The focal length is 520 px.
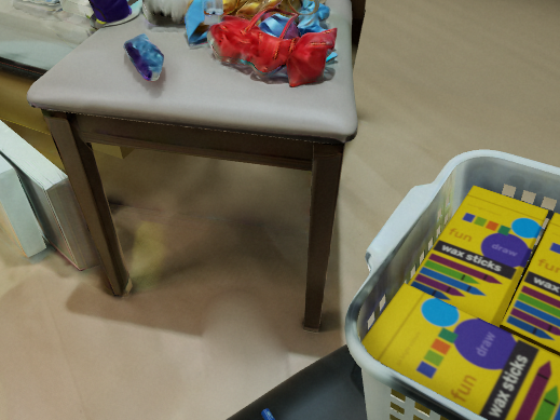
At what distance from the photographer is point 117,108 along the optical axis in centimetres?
65.7

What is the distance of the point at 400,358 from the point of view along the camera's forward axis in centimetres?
25.6

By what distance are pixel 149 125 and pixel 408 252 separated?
49.7cm

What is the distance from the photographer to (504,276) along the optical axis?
29.5 cm

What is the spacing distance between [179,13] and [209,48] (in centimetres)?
8.0

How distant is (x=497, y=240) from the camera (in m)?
0.316

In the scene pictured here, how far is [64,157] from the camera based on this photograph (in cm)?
75.8

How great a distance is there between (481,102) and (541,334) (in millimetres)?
1353

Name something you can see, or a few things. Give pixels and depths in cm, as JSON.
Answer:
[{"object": "cushioned stool", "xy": [321, 120], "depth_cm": 62.3}, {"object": "white basket", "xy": [505, 167], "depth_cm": 35.3}]

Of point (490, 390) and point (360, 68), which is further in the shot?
point (360, 68)

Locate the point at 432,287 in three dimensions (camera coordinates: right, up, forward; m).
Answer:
(0.084, -0.043, 0.293)

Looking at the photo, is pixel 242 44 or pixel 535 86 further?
pixel 535 86

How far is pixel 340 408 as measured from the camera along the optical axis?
1.313 ft

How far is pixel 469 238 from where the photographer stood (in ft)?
1.045

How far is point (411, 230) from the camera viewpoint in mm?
304

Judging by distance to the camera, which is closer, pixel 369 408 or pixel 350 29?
pixel 369 408

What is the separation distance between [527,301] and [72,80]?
0.605 metres

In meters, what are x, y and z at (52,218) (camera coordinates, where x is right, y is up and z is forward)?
(-0.420, -0.016, 0.946)
